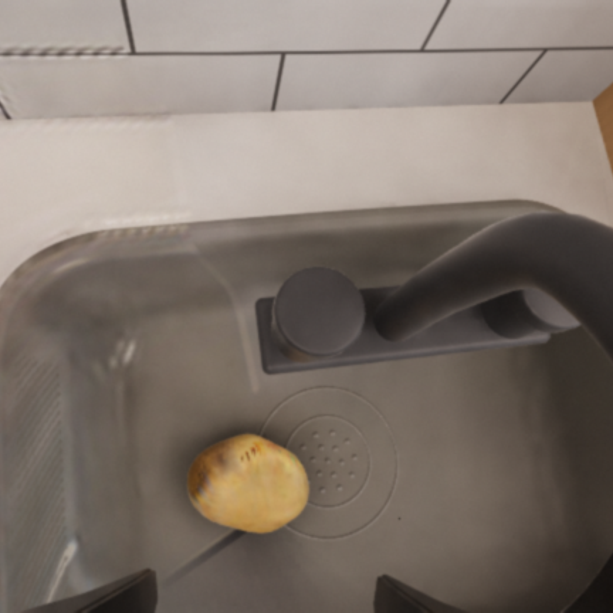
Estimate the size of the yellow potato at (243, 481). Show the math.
Real size ≈ 4.8 cm
Edge pixels: (191, 464), (306, 502)
Size in the image = √((306 - 191)² + (502 - 464)²) = 121 px
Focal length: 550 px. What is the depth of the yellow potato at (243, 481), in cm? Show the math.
Distance = focal length · real size / size in the image = 550 · 4.8 / 121 = 21.8 cm
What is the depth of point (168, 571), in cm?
22.5
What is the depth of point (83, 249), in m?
0.192
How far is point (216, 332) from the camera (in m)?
0.251
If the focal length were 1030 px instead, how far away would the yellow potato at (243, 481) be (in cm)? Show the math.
Distance = focal length · real size / size in the image = 1030 · 4.8 / 121 = 40.9 cm
